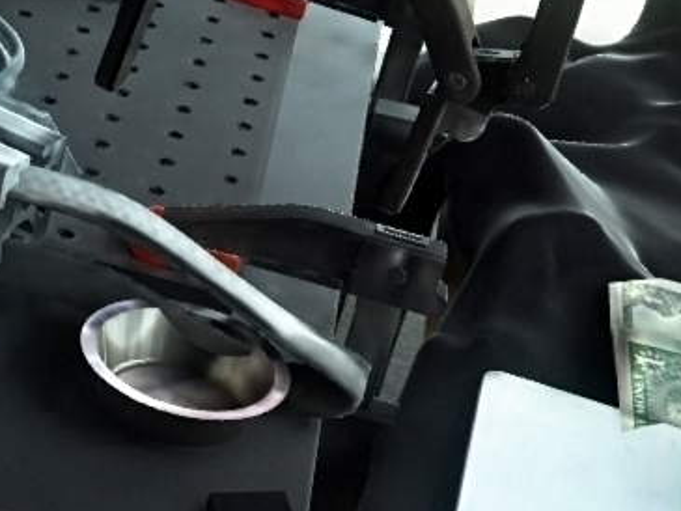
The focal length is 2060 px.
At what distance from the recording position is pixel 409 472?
0.711 metres

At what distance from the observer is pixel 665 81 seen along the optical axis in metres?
1.071

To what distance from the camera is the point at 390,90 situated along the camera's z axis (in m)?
0.969

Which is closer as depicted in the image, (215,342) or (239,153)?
(215,342)

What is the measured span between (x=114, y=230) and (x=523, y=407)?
0.178 meters

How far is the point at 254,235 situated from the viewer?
712 mm

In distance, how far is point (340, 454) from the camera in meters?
0.742

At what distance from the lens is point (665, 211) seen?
95.3 centimetres

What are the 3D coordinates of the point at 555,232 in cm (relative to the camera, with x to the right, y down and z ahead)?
(8.7, -0.9, 83.8)

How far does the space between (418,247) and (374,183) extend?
0.275m

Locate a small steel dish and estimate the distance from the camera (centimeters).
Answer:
[165, 407], 62.2 centimeters

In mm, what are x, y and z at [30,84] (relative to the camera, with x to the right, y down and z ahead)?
(-122, -67, 811)

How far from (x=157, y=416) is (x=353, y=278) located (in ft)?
0.368

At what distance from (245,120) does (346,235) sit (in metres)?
0.143

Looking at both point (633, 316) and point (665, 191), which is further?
point (665, 191)

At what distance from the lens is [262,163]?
2.644ft

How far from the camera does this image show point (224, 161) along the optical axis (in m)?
0.798

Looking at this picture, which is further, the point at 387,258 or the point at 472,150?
the point at 472,150
